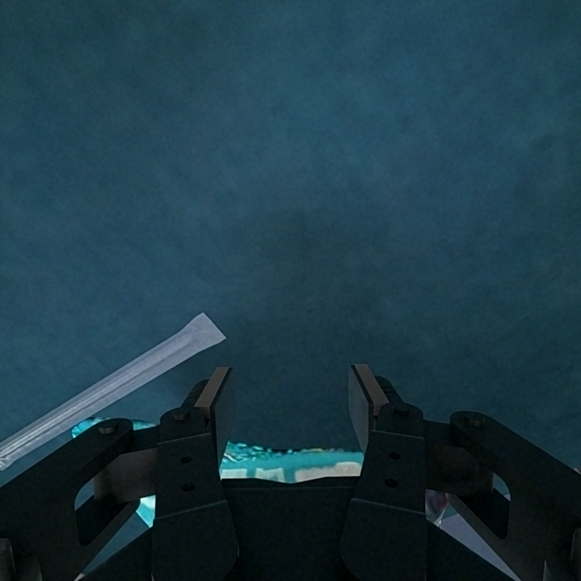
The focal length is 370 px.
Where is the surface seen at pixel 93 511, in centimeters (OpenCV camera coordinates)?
(-5.2, 5.8, 9.8)

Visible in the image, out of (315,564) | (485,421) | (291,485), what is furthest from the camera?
(485,421)

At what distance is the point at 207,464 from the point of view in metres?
0.08

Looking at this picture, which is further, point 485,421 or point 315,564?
point 485,421

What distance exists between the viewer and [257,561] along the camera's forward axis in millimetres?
61

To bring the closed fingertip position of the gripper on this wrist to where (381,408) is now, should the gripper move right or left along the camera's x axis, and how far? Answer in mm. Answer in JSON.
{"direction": "right", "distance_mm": 26}

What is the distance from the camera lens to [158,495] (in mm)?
68

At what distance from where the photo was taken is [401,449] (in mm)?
81

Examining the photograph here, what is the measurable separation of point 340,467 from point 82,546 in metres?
0.10

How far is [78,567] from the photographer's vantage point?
0.276 feet

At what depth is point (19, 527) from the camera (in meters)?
0.07

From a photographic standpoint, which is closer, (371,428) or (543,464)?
(543,464)

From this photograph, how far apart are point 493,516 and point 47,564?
102 mm

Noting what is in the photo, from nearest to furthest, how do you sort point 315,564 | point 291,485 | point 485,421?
point 315,564 → point 291,485 → point 485,421

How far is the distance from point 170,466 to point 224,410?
5.4 centimetres

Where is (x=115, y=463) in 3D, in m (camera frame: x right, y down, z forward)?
(-0.046, 0.046, 0.098)

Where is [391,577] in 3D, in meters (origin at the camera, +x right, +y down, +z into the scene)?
(0.013, 0.037, 0.048)

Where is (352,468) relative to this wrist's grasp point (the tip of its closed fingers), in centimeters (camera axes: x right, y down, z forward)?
(2.5, 3.2, 0.2)

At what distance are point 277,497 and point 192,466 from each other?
0.02m

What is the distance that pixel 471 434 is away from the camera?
0.310 feet

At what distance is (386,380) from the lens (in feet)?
0.46

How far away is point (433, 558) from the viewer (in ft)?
0.20

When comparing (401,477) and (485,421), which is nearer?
(401,477)

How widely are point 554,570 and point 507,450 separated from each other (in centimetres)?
2.6

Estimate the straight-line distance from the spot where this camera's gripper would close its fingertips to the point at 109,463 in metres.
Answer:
0.07
